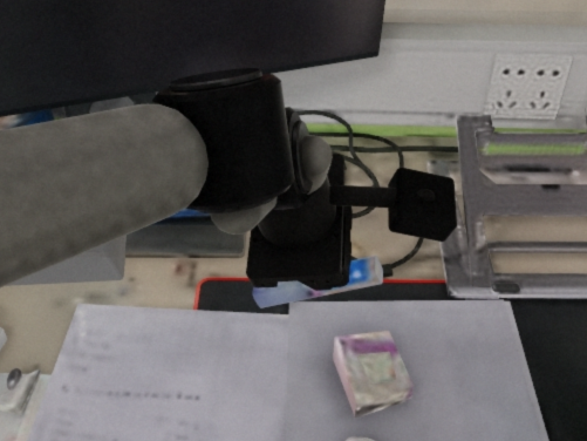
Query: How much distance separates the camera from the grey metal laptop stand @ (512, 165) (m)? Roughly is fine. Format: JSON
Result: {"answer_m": 0.87}
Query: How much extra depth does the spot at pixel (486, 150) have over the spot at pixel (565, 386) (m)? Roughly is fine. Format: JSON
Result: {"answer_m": 0.18}
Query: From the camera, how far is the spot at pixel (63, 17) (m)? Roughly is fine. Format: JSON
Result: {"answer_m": 0.65}
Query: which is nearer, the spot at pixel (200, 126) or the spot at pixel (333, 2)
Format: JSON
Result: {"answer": "spot at pixel (200, 126)"}
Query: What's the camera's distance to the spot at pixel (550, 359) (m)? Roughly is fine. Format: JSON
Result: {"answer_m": 0.68}
